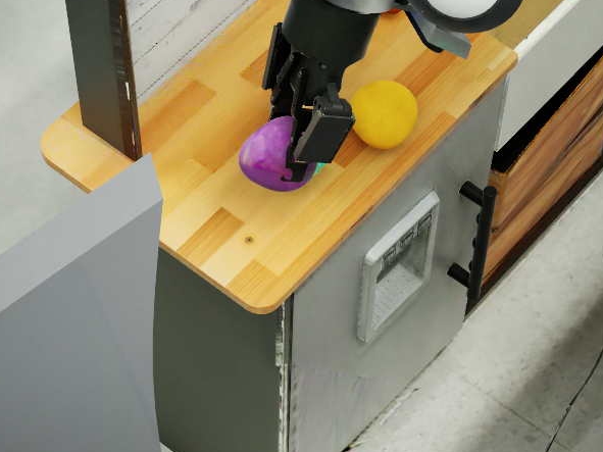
What is the depth value of the rounded yellow toy near column 375, row 107? Use a full sentence.
The rounded yellow toy near column 375, row 107 has a depth from the camera of 1.82 m.

Compare the surface at column 111, row 1 with the surface at column 9, row 258: which one is closer to the camera? Use a full sentence.
In this photo, of the surface at column 111, row 1 and the surface at column 9, row 258, the one closer to the camera is the surface at column 9, row 258.

Guess how far the surface at column 220, row 357 is from the lens. Use a full sentence.
The surface at column 220, row 357 is at a depth of 2.02 m.

Let me know the depth of the surface at column 588, row 186. Use a full sentence.
The camera is separated from the surface at column 588, row 186 by 2.47 m.

Say the depth of the surface at column 382, row 254. Use a full sentence.
The surface at column 382, row 254 appears at a camera distance of 1.92 m.

